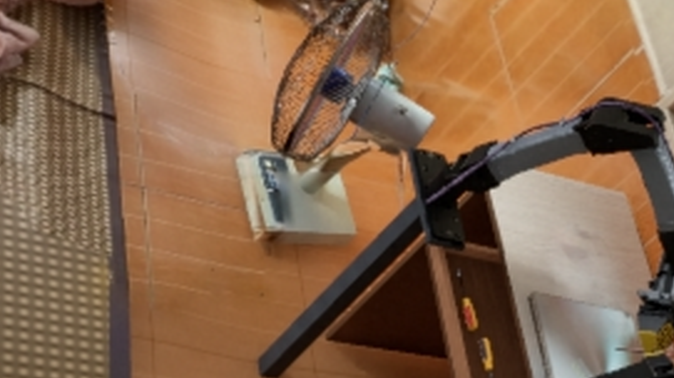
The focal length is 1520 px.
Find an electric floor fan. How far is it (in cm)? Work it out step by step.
Position in the image: (307, 185)
Edges: (256, 240), (382, 61)
Size in pixels = sqrt((382 - 256)^2 + (240 - 61)^2) = 219 px
Actual size: about 49.6 cm
Distance from the camera = focal length * actual size / size in pixels = 1520 * 49.6 / 219 = 344.3 cm
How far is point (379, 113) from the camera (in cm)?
319.9
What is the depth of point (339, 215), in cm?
352.1
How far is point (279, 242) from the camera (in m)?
3.427
